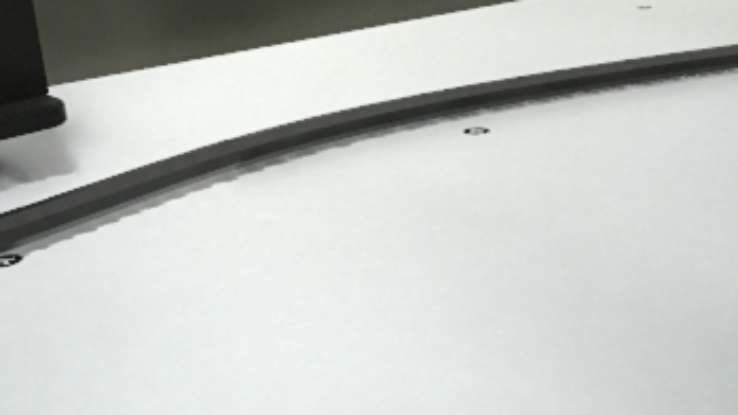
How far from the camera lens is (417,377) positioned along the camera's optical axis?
0.097 meters

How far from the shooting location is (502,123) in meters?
0.191

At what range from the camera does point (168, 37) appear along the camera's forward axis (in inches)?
29.86

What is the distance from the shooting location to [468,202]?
147 mm

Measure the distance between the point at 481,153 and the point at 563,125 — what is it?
0.023 m

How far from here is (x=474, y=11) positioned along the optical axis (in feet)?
1.150

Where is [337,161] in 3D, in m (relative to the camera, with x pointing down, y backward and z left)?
(-0.008, -0.173, 0.006)

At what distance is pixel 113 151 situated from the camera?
19.0cm

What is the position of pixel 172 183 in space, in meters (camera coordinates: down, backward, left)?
(-0.004, -0.156, 0.032)

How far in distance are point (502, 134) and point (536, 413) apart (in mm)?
100

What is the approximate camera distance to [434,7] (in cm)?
94.2

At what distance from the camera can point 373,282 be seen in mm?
120

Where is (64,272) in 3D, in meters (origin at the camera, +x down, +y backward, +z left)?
(0.009, -0.129, 0.041)

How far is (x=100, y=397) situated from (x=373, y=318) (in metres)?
0.031

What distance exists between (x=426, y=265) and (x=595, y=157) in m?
0.054

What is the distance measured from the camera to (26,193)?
6.51 inches
